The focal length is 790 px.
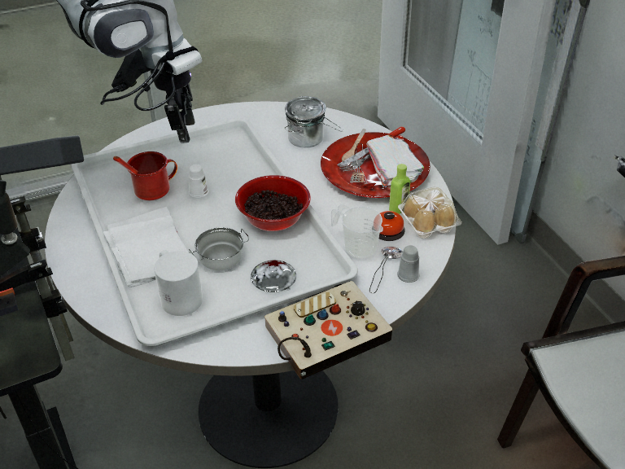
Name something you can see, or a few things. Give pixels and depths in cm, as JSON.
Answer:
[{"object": "silver pot", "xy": [225, 256], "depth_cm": 164.0}, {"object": "red mug", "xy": [150, 180], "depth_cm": 174.2}, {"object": "grey container", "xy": [409, 255], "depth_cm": 154.6}, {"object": "white container", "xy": [196, 186], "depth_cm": 176.8}, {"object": "wooden busy board", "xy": [329, 334], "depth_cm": 144.5}, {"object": "chair", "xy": [558, 365], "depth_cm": 181.3}]

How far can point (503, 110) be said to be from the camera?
8.150ft

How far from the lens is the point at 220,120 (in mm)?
2042

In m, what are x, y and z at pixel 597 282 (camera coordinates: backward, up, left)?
(-2.501, -0.154, -0.908)

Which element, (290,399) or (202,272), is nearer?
(202,272)

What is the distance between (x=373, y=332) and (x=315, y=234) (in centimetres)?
32.2

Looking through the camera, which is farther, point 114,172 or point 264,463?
point 264,463

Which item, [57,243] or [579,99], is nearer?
[57,243]

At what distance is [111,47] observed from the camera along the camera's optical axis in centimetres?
144.5

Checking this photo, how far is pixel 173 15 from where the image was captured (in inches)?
59.10

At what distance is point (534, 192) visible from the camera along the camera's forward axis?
261.1 centimetres

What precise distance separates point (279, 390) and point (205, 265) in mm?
696

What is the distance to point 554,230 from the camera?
2652 mm

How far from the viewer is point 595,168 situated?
7.766ft

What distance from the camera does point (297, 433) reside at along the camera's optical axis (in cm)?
216.2

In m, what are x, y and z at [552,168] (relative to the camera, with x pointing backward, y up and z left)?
(-2.570, 0.217, -0.783)

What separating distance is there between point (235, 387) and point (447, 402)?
613mm

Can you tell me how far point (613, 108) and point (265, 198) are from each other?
43.44 inches
